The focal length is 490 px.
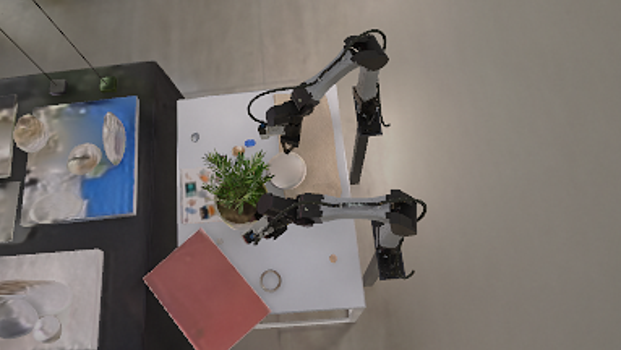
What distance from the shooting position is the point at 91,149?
1746mm

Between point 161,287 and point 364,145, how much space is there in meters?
1.010

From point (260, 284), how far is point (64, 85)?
1.158 metres

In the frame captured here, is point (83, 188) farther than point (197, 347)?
Yes

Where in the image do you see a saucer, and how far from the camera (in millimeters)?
(294, 175), 1706 millimeters

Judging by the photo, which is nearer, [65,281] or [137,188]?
[65,281]

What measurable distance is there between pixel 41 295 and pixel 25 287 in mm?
61

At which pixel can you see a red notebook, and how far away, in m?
(208, 279), 1.627 m

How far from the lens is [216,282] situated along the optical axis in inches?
63.88

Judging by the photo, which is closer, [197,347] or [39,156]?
[197,347]

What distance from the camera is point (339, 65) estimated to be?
145.5cm

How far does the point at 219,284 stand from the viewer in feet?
5.317

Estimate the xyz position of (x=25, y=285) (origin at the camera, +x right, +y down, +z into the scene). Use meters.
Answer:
(-0.920, 0.359, 1.516)

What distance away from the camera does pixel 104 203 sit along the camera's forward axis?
173.6cm

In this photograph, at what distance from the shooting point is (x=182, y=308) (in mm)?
1594

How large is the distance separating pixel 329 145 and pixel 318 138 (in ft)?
0.158

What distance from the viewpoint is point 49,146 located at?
1822 mm

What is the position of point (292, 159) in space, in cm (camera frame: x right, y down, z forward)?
(-6.4, -5.4, 172.6)

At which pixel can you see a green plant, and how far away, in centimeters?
(245, 188), 161.2 centimeters

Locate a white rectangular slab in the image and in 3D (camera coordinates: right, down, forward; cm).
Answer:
(12, 302), at (-94.0, 40.2, 147.8)

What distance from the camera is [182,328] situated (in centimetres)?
157.3
